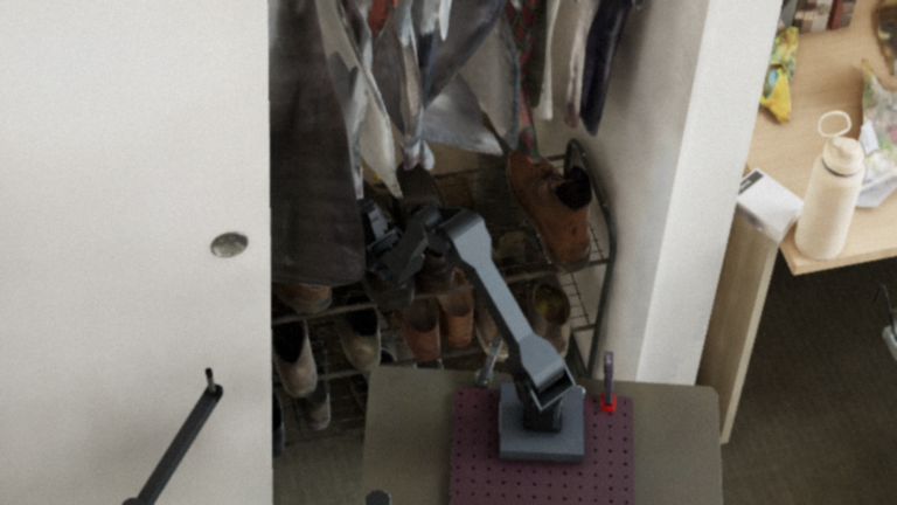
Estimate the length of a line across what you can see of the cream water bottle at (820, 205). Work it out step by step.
True span ≈ 8.9 cm
Edge pixels: (803, 201), (852, 214)
Span in pixels = √((852 − 803)² + (214 − 201)²) = 51 px
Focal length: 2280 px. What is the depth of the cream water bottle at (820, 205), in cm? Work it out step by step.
Depth = focal length × true span ÷ span in pixels = 2280 × 8.9 ÷ 51 = 397.9 cm
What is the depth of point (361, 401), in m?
4.769
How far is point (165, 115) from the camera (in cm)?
351.2
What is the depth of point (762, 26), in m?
3.700
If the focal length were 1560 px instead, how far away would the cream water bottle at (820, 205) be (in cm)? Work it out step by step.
Depth = focal length × true span ÷ span in pixels = 1560 × 8.9 ÷ 51 = 272.2 cm
